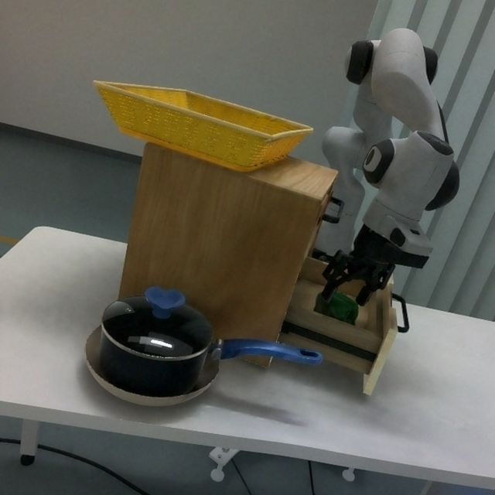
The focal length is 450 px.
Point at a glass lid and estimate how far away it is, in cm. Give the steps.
Location: (138, 329)
Endpoints: (101, 323), (210, 323)
Apparent size = 210 - 101 = 109 px
Physical size ≈ 17.0 cm
Depth = focal length × physical size / apparent size = 450 × 17.0 / 109 = 70.2 cm
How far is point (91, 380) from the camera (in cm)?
68.5
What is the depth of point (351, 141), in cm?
135.2
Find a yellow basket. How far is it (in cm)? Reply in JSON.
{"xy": [199, 119], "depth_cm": 71.1}
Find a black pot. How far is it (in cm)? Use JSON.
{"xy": [122, 364], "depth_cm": 64.3}
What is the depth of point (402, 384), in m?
0.899
